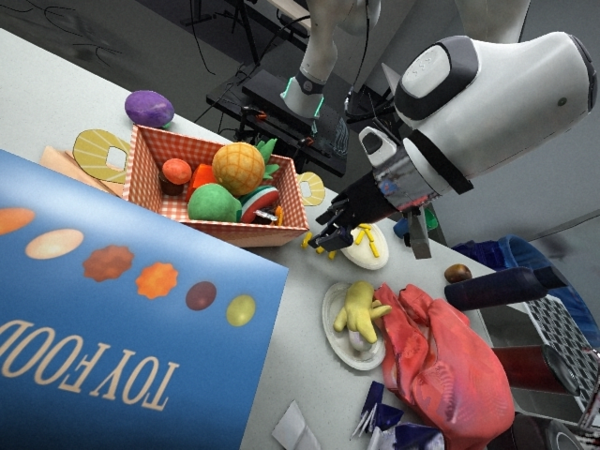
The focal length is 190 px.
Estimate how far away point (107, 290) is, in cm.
12.3
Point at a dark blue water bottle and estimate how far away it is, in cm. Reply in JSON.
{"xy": [469, 297], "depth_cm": 49.7}
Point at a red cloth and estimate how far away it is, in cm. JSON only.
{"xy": [444, 389], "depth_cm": 29.3}
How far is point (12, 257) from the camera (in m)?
0.113
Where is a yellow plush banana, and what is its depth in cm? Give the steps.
Pixel: (361, 300)
Edges: (349, 340), (374, 290)
Span in the image = sqrt((374 - 349)^2 + (340 - 290)^2) = 56 px
Physical span ≈ 10.3 cm
Depth = focal length * physical span / span in the image = 190 * 10.3 / 56 = 34.9 cm
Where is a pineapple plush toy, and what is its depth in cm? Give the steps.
Pixel: (239, 164)
Edges: (243, 142), (248, 193)
Span in the image = sqrt((248 - 243)^2 + (193 - 142)^2) = 51 px
Physical span ≈ 7.9 cm
Depth = focal length * physical span / span in the image = 190 * 7.9 / 51 = 29.4 cm
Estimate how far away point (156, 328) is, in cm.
12.5
